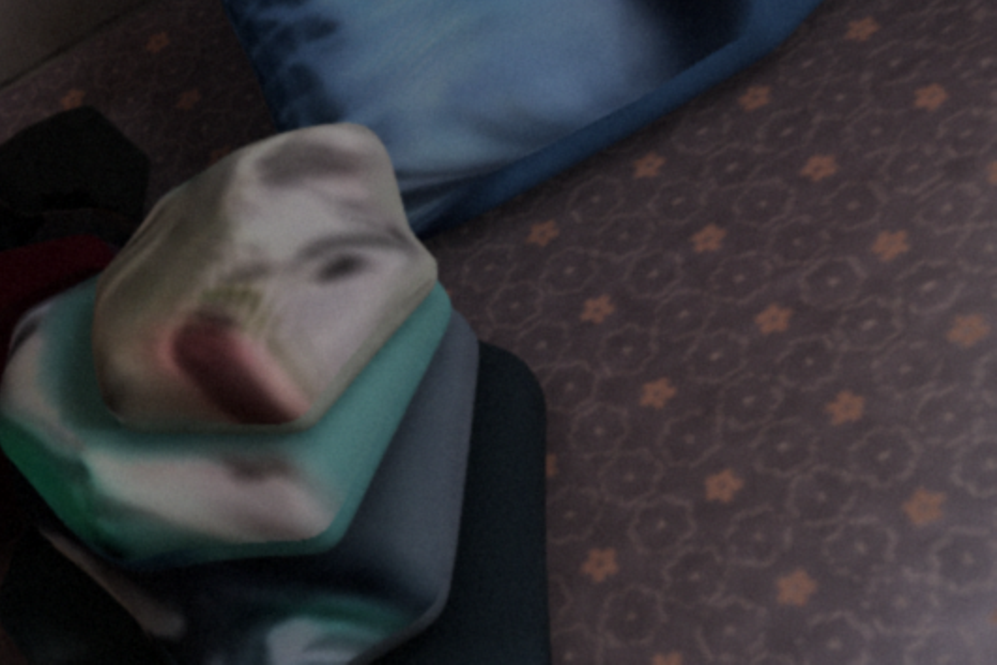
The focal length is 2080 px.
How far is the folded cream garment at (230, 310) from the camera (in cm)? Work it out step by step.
True span ~ 22.8 cm
Opposite edges: (95, 378), (407, 222)
Apparent span = sqrt((407 - 95)**2 + (378 - 222)**2) = 349 px
Distance = focal length * true span / apparent span = 2080 * 22.8 / 349 = 135.9 cm
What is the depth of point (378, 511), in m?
1.332
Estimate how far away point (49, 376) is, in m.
1.444
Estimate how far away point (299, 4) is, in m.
1.646
